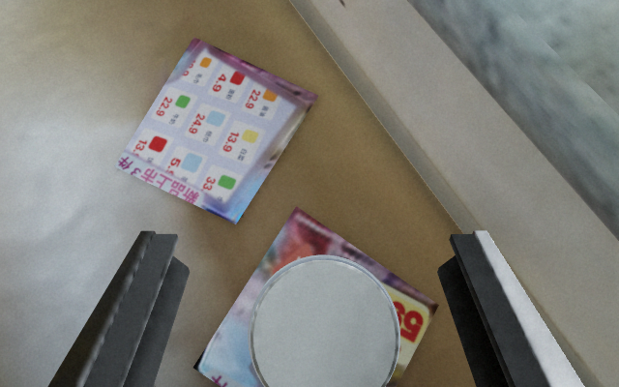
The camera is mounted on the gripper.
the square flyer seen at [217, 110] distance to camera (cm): 32
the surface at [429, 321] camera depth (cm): 26
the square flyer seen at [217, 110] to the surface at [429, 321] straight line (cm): 24
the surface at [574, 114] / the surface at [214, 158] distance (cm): 25
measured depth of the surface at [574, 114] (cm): 13
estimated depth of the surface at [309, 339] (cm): 14
